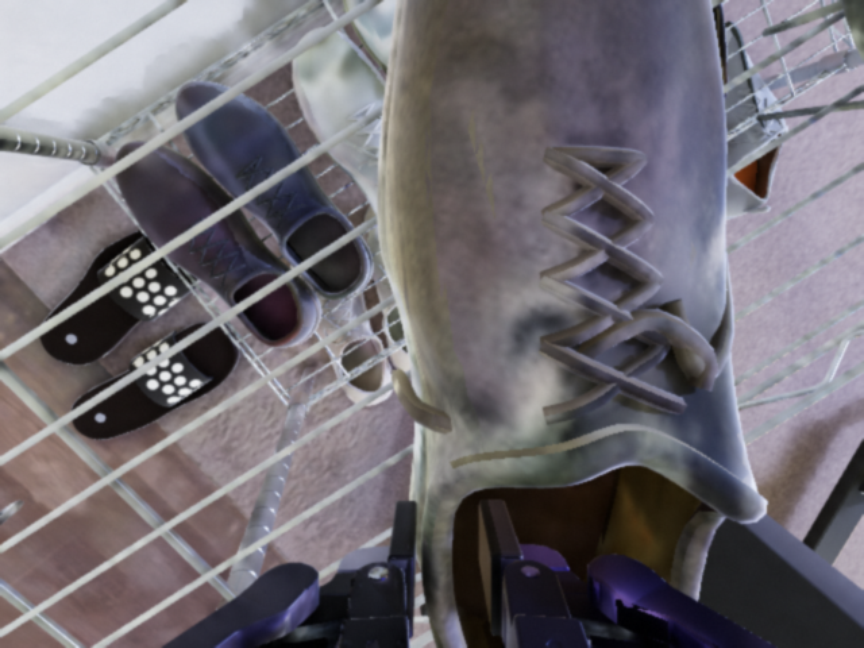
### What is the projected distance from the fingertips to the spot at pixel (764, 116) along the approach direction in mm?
133 millimeters

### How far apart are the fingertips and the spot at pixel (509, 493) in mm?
32 millimeters

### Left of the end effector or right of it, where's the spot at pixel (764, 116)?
right

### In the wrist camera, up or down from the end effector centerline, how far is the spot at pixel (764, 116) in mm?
up: 180 millimeters

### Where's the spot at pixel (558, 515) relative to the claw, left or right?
right

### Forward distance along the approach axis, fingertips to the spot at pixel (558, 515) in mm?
26 millimeters

